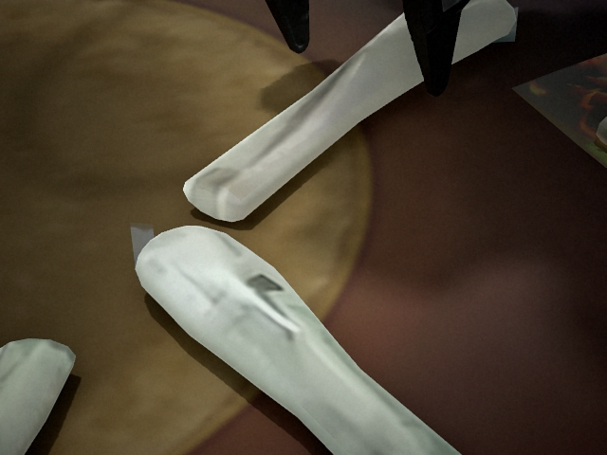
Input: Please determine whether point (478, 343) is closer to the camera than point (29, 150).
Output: yes
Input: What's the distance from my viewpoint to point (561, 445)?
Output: 52.7 centimeters
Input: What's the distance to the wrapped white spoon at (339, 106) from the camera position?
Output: 66.8 centimeters
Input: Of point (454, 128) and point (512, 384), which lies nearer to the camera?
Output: point (512, 384)
